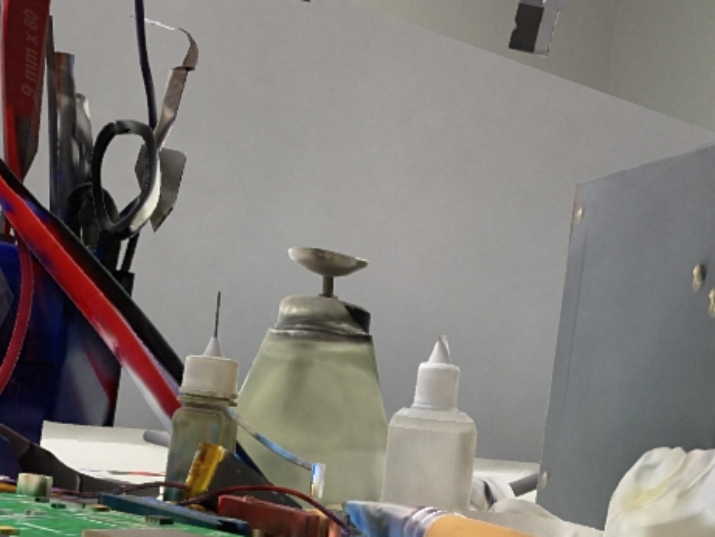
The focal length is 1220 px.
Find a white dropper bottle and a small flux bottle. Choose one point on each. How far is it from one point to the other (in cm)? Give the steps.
White dropper bottle: at (416, 463), depth ≈ 45.1 cm
Small flux bottle: at (188, 430), depth ≈ 39.6 cm
Difference in the image plane ≈ 7.9 cm
Depth difference = 45.1 - 39.6 = 5.5 cm
Total distance = √(difference in the image plane² + depth difference²) = √(7.9² + 5.5²) = 9.6 cm
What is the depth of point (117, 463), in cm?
68.9
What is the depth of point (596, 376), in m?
0.553
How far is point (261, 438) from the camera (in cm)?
37.8
